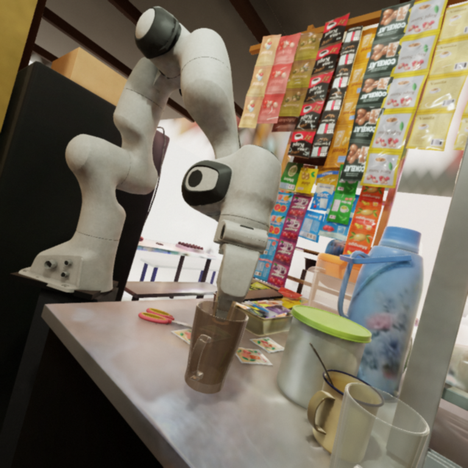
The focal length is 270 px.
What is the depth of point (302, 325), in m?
0.467
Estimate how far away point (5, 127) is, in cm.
88.6
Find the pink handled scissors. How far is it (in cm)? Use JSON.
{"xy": [158, 318], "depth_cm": 63.8}
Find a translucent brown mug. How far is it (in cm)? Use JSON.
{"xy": [202, 376], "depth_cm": 37.4}
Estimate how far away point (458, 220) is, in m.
0.383
